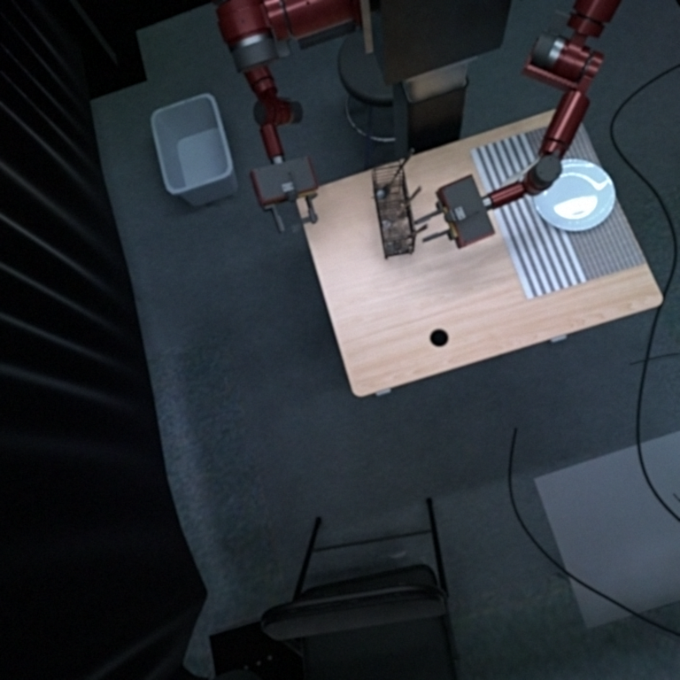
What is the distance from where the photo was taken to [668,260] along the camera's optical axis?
1979 millimetres

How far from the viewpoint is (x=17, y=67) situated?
1738 millimetres

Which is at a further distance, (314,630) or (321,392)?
(321,392)

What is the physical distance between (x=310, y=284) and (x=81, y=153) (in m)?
1.001

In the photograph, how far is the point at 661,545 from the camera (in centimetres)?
177.2

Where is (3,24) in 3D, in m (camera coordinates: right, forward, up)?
(-1.079, 1.720, 1.011)

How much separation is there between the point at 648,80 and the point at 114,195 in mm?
2262

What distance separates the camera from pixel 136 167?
2.355 m

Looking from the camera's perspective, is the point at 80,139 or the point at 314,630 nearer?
the point at 314,630

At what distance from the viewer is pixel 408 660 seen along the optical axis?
1418 millimetres

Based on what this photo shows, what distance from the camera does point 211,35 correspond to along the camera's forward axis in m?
2.465

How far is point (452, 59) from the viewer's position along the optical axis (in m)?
1.241

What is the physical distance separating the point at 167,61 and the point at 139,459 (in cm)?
183.1

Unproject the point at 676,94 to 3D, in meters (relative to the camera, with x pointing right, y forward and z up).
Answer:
(1.328, 2.121, 0.971)

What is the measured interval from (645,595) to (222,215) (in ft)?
6.791

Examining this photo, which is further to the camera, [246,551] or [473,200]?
[246,551]

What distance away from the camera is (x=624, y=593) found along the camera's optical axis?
5.754 ft
